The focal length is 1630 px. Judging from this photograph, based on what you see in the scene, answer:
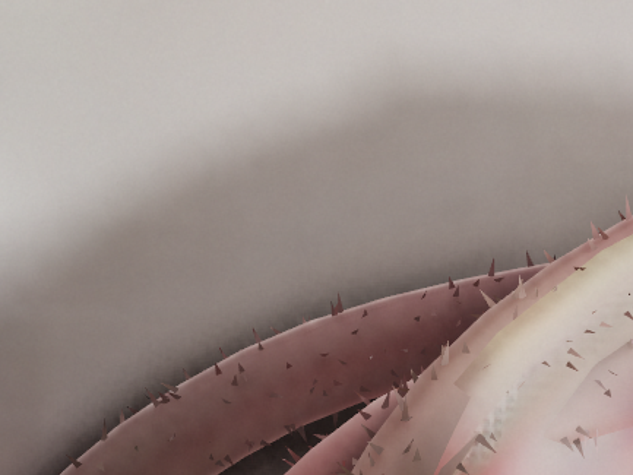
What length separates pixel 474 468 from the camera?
81 millimetres

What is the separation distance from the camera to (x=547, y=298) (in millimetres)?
82

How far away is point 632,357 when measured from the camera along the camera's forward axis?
0.284ft

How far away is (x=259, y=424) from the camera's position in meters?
0.10

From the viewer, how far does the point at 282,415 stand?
0.10 metres

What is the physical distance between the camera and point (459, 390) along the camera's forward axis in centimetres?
7.9

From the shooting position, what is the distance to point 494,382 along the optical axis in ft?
0.26

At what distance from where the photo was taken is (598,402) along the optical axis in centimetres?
8.7
